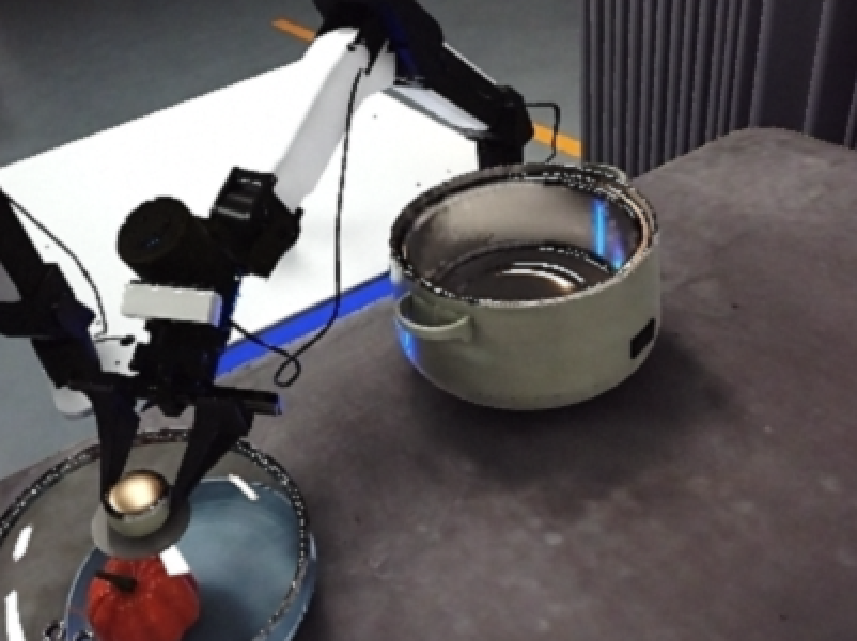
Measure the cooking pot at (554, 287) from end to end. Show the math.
True span ~ 22.8 cm
Endpoints: (393, 286), (660, 286)
Span in pixels = 660 - 393 = 267 px
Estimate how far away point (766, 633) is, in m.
0.51
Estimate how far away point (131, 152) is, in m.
1.34
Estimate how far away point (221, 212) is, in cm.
64.8
